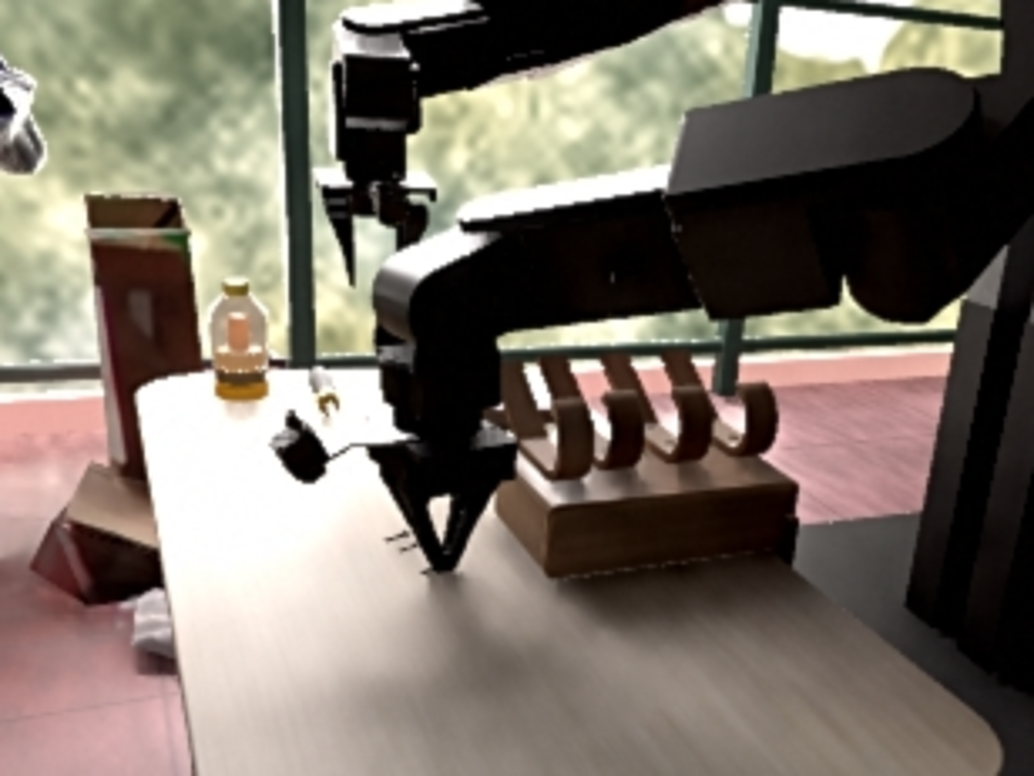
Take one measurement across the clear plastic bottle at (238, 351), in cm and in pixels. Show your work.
Actual size: about 11.2 cm
Endpoints: (238, 279), (238, 402)
Apparent size = 402 - 279 = 123 px
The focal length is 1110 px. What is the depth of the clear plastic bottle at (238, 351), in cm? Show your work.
Depth = focal length * actual size / apparent size = 1110 * 11.2 / 123 = 101.1 cm
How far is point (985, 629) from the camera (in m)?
1.12
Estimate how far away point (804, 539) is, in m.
1.39
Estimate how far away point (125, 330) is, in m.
1.71
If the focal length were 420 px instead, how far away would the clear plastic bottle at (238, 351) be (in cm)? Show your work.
Depth = focal length * actual size / apparent size = 420 * 11.2 / 123 = 38.2 cm
